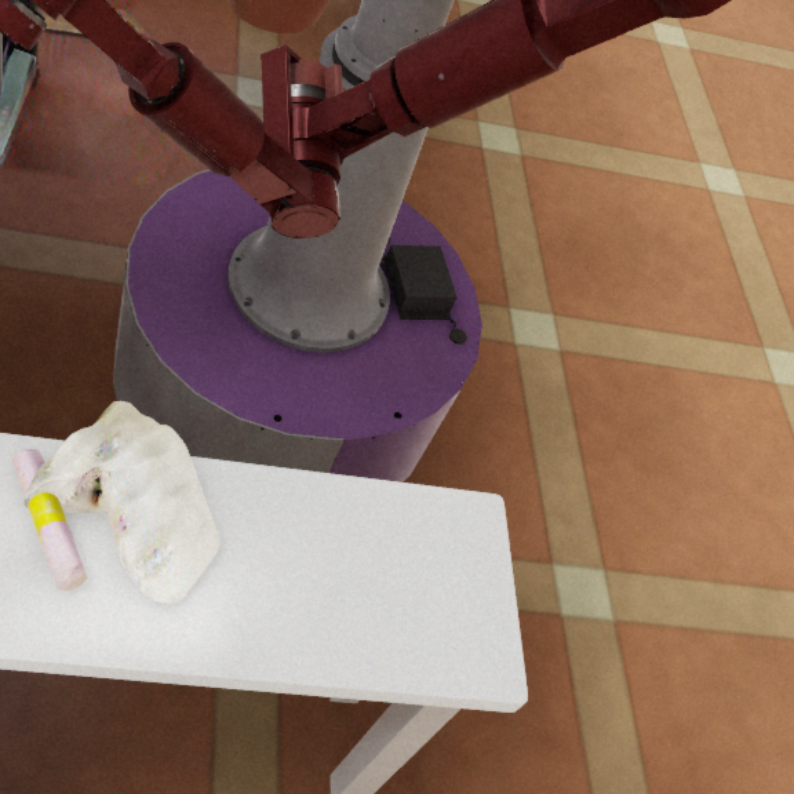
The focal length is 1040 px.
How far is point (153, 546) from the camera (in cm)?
103.7
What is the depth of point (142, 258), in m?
1.56
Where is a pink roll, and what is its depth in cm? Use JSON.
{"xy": [69, 579], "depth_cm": 100.6}
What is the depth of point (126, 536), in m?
1.04
